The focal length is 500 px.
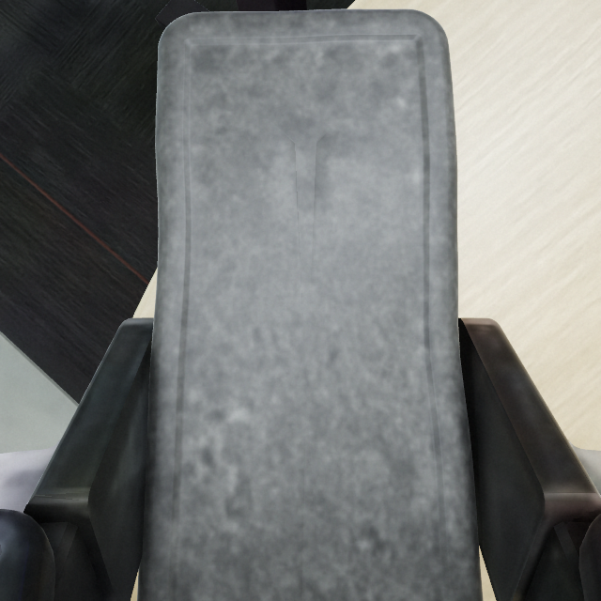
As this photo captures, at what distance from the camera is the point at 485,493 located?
68mm

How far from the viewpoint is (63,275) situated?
92.7 centimetres

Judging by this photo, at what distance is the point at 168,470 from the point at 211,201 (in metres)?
0.04

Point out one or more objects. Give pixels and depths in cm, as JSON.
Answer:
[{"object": "whiteboard eraser", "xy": [288, 111], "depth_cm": 8.0}]

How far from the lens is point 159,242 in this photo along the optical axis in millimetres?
77

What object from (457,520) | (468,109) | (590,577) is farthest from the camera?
(468,109)

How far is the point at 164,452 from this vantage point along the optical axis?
0.233 feet

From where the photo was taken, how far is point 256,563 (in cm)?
6.9

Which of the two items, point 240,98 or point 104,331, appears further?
point 104,331

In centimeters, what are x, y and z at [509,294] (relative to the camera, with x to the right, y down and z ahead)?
(7.0, -0.2, 16.9)

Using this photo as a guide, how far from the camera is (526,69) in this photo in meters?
0.18

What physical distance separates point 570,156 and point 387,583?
0.16 m

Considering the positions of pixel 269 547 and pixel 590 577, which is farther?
pixel 269 547

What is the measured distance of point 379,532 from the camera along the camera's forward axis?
0.07m

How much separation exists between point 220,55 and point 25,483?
6.8cm

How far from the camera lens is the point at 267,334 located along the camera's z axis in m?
0.07

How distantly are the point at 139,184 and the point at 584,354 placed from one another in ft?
2.93

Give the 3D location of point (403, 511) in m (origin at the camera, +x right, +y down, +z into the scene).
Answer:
(0.014, 0.029, 0.069)
